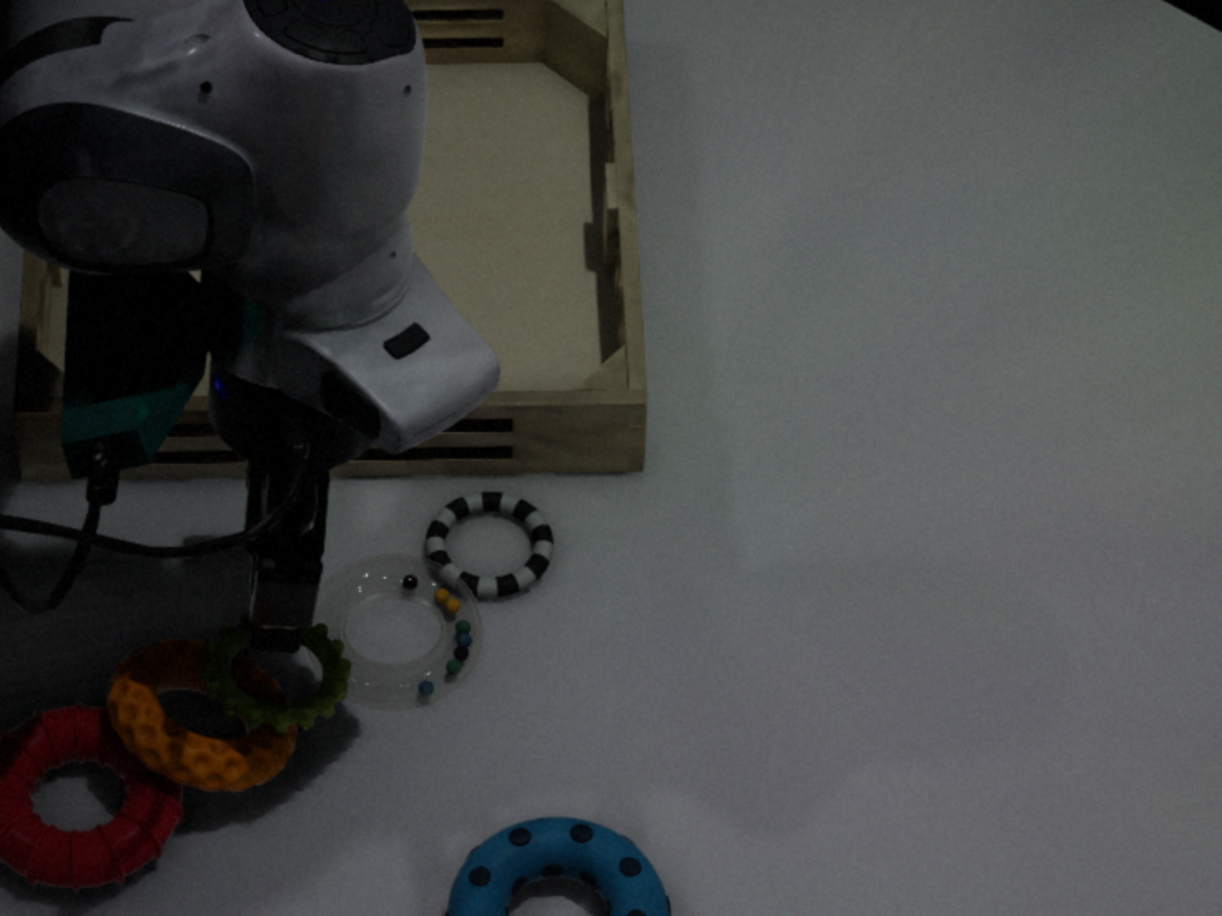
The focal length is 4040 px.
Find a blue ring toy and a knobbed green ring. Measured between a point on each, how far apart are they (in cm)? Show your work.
Blue ring toy: at (504, 855), depth: about 177.5 cm
Knobbed green ring: at (240, 705), depth: about 181.5 cm
Difference in the image plane: about 13.3 cm
Depth difference = 181.5 - 177.5 = 4.0 cm
Total distance = sqrt(difference in the image plane^2 + depth difference^2) = sqrt(13.3^2 + 4.0^2) = 13.9 cm
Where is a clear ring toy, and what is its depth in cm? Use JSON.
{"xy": [376, 692], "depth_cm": 184.4}
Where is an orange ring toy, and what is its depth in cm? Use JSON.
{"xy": [168, 738], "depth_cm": 179.3}
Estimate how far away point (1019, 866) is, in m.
1.800
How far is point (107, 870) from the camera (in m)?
1.785
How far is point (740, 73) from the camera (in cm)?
211.7
